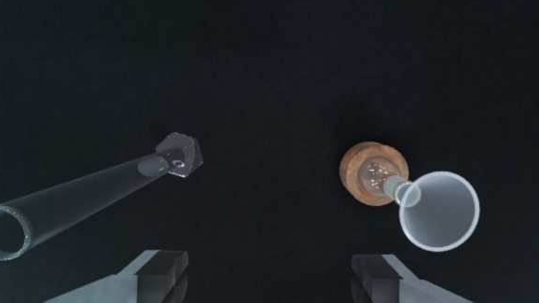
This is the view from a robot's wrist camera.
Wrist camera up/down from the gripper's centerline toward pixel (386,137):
up
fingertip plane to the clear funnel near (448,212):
4.0 inches
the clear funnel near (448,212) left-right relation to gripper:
right
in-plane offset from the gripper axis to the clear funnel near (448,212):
right: 5.9 inches, down: 0.5 inches
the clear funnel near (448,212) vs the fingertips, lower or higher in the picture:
higher
